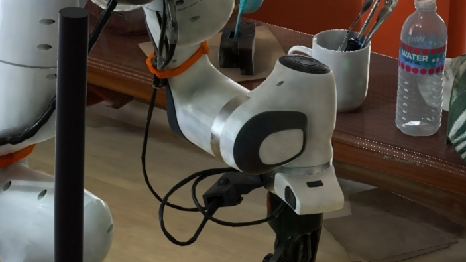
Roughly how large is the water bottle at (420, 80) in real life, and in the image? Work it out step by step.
Physical span ≈ 18.2 cm
Edge pixels: (416, 135), (426, 11)
Apparent span = √((426 − 416)² + (135 − 11)²) = 124 px
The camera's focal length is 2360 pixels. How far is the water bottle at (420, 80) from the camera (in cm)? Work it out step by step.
Depth = focal length × physical span ÷ apparent span = 2360 × 18.2 ÷ 124 = 346.4 cm
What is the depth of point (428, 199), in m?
3.36
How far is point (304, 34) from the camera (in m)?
3.65
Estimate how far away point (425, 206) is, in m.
3.37
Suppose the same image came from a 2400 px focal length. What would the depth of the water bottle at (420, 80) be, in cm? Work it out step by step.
Depth = focal length × physical span ÷ apparent span = 2400 × 18.2 ÷ 124 = 352.3 cm
